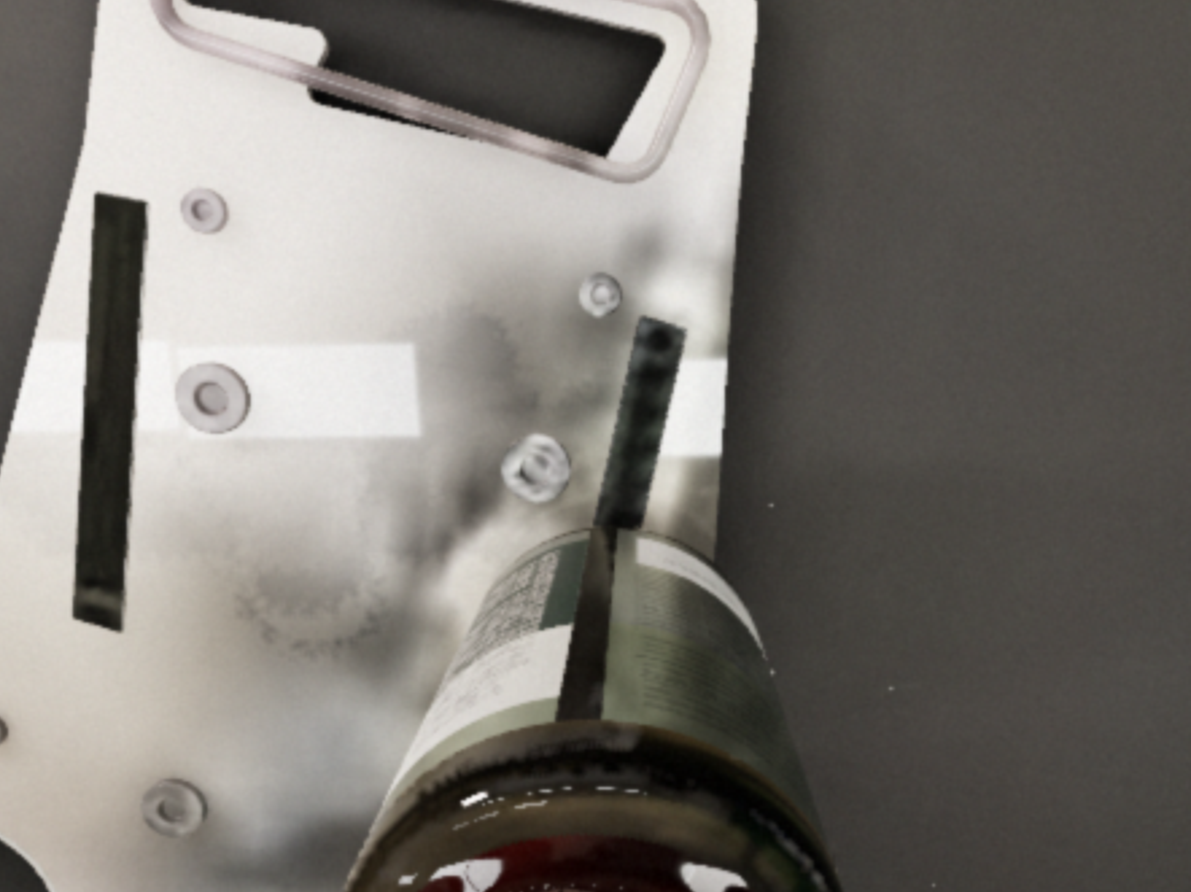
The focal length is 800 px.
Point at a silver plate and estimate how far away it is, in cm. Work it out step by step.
Position in the image: (165, 548)
Endpoints: (27, 365), (716, 508)
Size in pixels = sqrt((716 - 27)^2 + (508 - 365)^2) = 704 px
Physical size ≈ 15.0 cm
Depth = focal length * physical size / size in pixels = 800 * 15.0 / 704 = 17.0 cm
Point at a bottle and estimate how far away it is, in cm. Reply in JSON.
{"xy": [613, 710], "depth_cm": 9.6}
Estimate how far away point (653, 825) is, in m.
0.084
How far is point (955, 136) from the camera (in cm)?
18.1
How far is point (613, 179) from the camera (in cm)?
16.0
